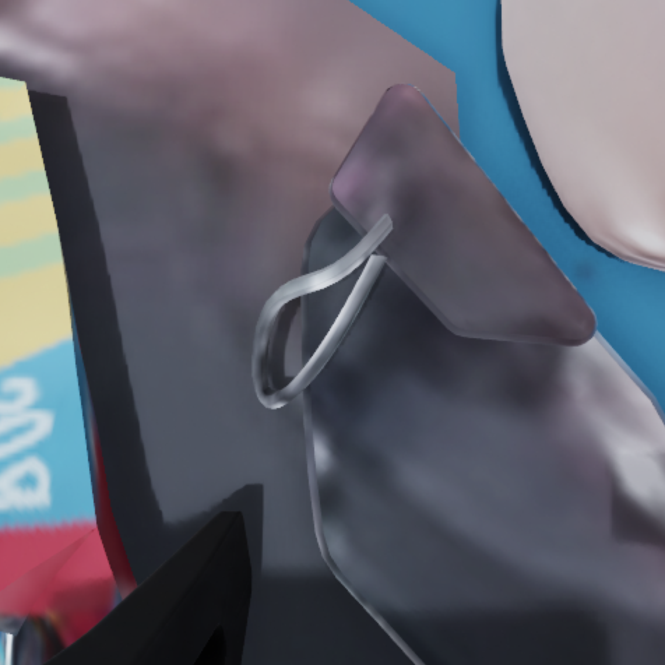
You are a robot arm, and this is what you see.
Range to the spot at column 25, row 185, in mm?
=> about 133mm
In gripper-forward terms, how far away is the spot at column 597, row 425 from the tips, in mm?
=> about 6mm
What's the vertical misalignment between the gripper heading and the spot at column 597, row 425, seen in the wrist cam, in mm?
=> 16mm up
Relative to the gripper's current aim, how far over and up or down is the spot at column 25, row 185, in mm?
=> 65mm to the left, 42mm up
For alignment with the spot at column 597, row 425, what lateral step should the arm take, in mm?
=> 16mm to the right
